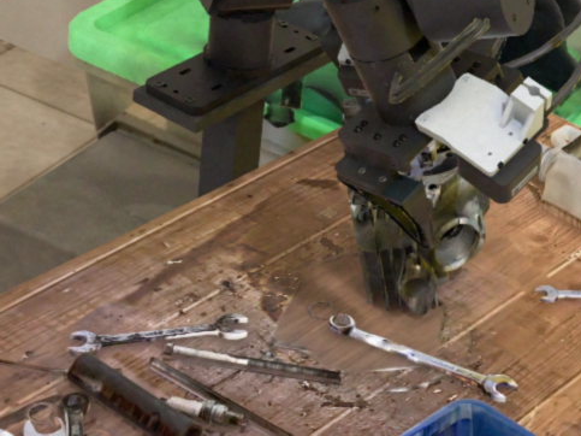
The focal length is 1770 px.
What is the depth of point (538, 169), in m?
1.127
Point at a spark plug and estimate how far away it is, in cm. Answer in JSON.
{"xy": [214, 411], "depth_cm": 129.4}
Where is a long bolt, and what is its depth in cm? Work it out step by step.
Position in the image: (250, 361)
Edges: (163, 347), (338, 376)
Apparent size = √((338 - 163)² + (376 - 347)²) = 177 px
Actual size ≈ 13.6 cm
Depth = focal length · actual size / apparent size = 1770 · 13.6 / 177 = 136.0 cm
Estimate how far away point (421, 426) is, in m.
1.272
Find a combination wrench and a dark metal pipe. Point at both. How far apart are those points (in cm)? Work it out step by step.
Combination wrench: pixel (361, 335), depth ≈ 141.0 cm
Dark metal pipe: pixel (152, 422), depth ≈ 126.6 cm
Difference across the image ≈ 14.9 cm
Depth difference = 141.0 - 126.6 = 14.4 cm
Straight-line distance = √(difference across the image² + depth difference²) = √(14.9² + 14.4²) = 20.7 cm
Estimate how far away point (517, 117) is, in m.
1.115
